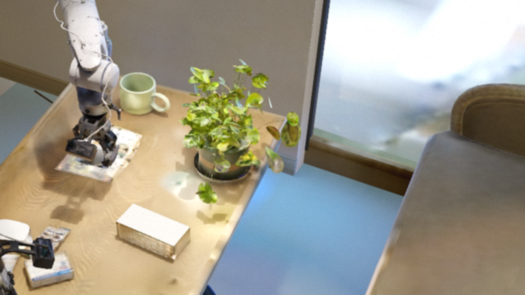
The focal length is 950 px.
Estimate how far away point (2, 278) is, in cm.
184.4
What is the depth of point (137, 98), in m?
2.667
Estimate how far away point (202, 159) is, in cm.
249.4
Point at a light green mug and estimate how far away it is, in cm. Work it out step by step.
Pixel: (140, 101)
Edges: (141, 73), (146, 113)
Span in the image = √((146 - 141)² + (113 - 73)²) = 40 px
Physical span ≈ 11.9 cm
Distance = focal length × physical span / span in the image = 950 × 11.9 / 40 = 282.6 cm
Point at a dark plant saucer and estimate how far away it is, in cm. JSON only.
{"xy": [238, 179], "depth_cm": 250.5}
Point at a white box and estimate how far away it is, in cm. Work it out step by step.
Pixel: (130, 224)
Edges: (120, 217), (187, 246)
Span in the image = √((187 - 120)² + (246 - 217)²) = 73 px
Physical span ≈ 17.6 cm
Distance = focal length × physical span / span in the image = 950 × 17.6 / 73 = 229.0 cm
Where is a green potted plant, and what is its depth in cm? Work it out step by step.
Pixel: (226, 151)
Edges: (218, 178), (222, 78)
Span in the image = √((222 - 218)² + (178 - 78)²) = 100 px
Physical span ≈ 27.3 cm
Distance = focal length × physical span / span in the image = 950 × 27.3 / 100 = 259.4 cm
